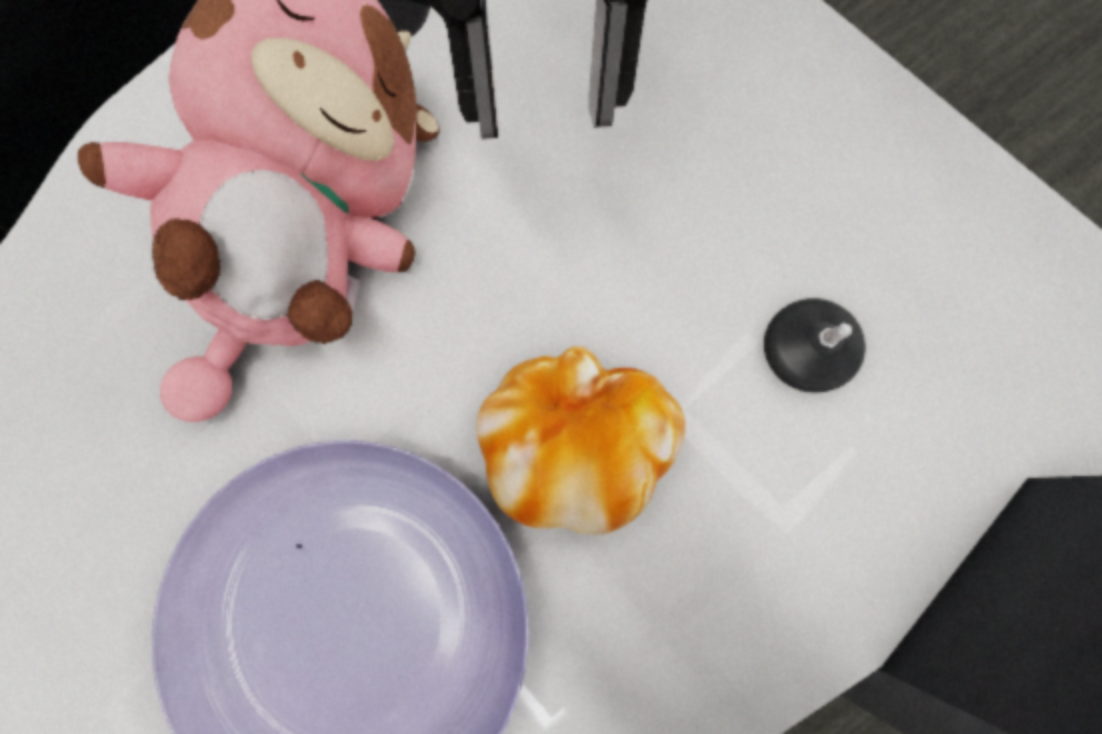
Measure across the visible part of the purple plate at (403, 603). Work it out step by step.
Real size ≈ 19.9 cm
Opposite edges: (160, 704), (519, 568)
Size in pixels = sqrt((519 - 160)^2 + (704 - 568)^2) = 384 px
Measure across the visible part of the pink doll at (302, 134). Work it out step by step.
Real size ≈ 15.1 cm
Opposite edges: (129, 195), (415, 95)
Size in pixels = sqrt((415 - 129)^2 + (195 - 95)^2) = 303 px
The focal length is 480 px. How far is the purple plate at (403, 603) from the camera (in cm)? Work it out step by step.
Depth = focal length * real size / size in pixels = 480 * 19.9 / 384 = 24.9 cm
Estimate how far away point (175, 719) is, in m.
0.24
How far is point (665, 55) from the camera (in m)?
0.31
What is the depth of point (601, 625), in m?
0.27
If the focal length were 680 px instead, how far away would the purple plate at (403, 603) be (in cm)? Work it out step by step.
Depth = focal length * real size / size in pixels = 680 * 19.9 / 384 = 35.2 cm
